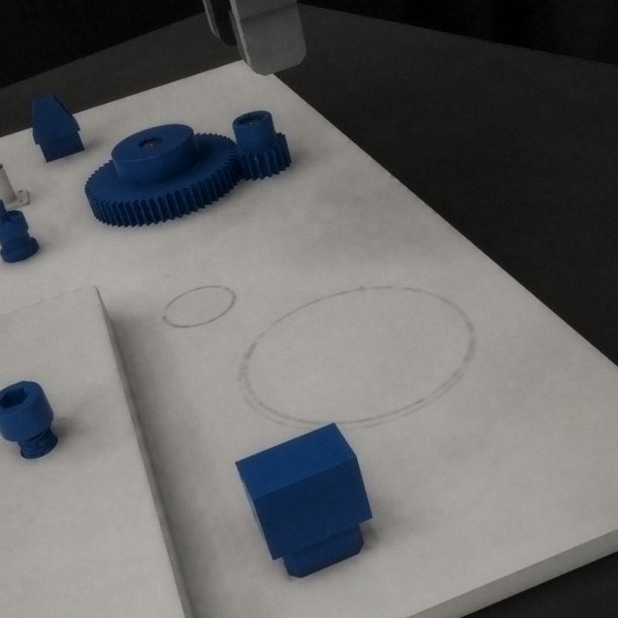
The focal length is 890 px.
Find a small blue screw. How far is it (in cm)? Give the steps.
Position in the image: (28, 411)
Opposite edges: (8, 386), (43, 455)
Size in pixels = √((43 - 8)² + (455 - 386)²) = 77 px
True size ≈ 1.8 cm
Distance from the camera = focal length · true size / size in pixels = 890 · 1.8 / 77 = 20.8 cm
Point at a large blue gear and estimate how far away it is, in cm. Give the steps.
Position in the image: (136, 174)
Opposite edges: (85, 193), (234, 156)
Size in pixels = √((234 - 85)² + (193 - 156)²) = 154 px
True size ≈ 6.0 cm
Distance from the camera = focal length · true size / size in pixels = 890 · 6.0 / 154 = 34.7 cm
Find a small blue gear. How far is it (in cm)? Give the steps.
Position in the image: (263, 157)
Opposite edges: (247, 113), (268, 177)
Size in pixels = √((268 - 247)² + (177 - 113)²) = 67 px
True size ≈ 2.7 cm
Distance from the camera = focal length · true size / size in pixels = 890 · 2.7 / 67 = 35.9 cm
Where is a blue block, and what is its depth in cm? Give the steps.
Position in the image: (55, 119)
Opposite edges: (44, 97), (64, 156)
Size in pixels = √((64 - 44)² + (156 - 97)²) = 62 px
True size ≈ 2.7 cm
Distance from the camera = focal length · true size / size in pixels = 890 · 2.7 / 62 = 38.8 cm
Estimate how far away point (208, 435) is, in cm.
22.5
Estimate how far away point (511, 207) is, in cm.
30.3
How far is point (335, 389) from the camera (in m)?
0.229
